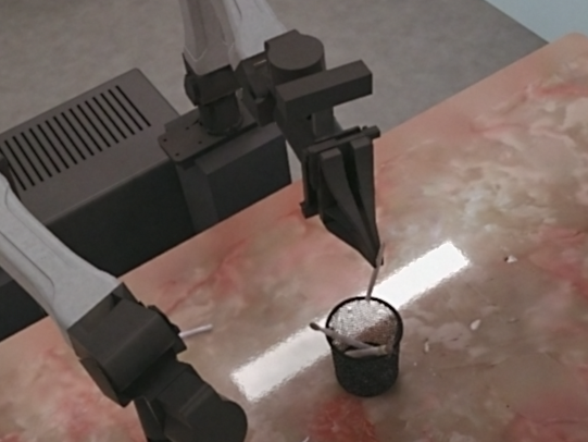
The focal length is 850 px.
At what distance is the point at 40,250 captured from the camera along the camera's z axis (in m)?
0.768

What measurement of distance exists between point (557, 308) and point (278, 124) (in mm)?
426

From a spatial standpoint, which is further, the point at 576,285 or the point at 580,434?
the point at 576,285

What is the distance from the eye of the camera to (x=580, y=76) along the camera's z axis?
1325 mm

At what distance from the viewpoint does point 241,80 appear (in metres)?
0.975

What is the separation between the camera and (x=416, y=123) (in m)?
1.297

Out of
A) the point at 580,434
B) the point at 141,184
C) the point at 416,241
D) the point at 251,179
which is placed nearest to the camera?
the point at 580,434

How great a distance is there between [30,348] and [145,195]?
424 mm

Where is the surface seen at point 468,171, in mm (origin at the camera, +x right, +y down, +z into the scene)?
(249, -70, 1223)

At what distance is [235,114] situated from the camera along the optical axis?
50.87 inches

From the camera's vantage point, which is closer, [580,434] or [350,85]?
[350,85]

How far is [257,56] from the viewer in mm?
955

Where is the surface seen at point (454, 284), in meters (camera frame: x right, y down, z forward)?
(0.206, 0.082, 1.100)

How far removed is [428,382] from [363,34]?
1.782 m

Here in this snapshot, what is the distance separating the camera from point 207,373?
1.051m

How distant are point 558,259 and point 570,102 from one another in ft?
0.981

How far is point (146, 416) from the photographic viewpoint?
2.525ft

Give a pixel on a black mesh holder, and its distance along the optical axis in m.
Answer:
[367,388], 0.987 m
